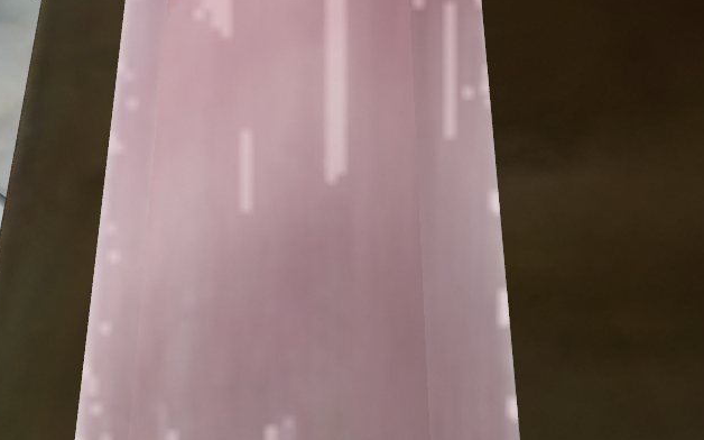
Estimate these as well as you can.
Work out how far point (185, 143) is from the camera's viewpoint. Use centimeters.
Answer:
10.6cm
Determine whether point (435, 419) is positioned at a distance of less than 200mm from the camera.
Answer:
Yep
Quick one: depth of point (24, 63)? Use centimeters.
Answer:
125.4cm
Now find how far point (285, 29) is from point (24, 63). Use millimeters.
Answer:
1205mm
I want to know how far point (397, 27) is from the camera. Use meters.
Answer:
0.112m
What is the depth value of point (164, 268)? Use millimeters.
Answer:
100mm
